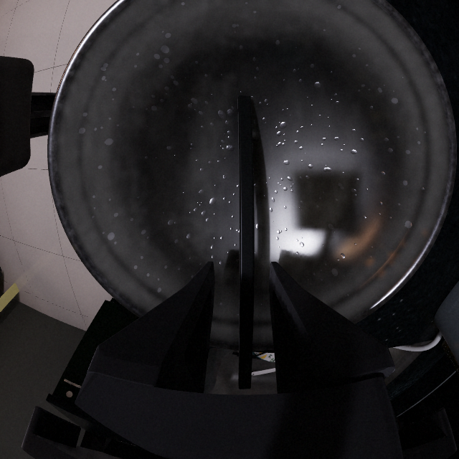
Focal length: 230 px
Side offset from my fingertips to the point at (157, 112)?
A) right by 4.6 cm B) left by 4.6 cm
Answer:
B
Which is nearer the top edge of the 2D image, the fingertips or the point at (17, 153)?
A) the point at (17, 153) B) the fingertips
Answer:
A
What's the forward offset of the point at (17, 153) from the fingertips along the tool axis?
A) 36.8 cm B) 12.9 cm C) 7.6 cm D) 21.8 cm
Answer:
B
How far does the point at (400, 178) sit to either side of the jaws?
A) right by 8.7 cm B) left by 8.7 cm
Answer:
A
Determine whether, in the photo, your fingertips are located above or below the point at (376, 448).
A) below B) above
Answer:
B
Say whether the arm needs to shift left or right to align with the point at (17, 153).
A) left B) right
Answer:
A
